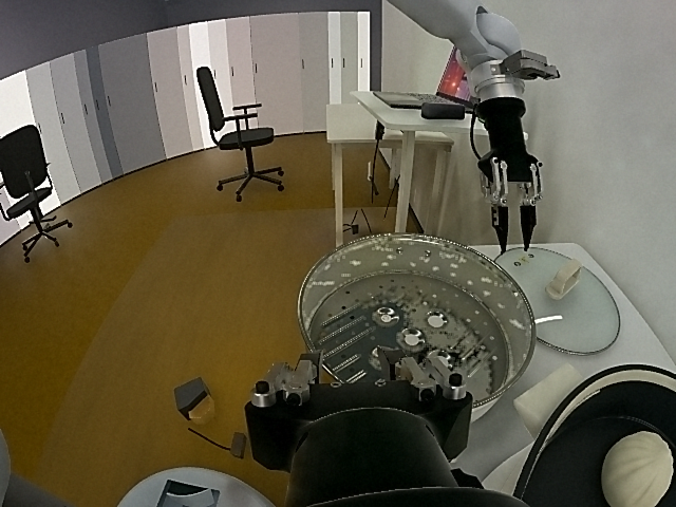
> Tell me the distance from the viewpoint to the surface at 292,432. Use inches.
3.6 inches
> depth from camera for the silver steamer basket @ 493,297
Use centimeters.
41.5 centimeters
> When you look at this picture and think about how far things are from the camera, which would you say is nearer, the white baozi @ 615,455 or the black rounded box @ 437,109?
the white baozi
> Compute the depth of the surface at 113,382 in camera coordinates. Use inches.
40.6 inches
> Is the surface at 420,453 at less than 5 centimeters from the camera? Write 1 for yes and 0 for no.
0
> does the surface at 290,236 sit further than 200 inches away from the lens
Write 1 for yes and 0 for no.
0
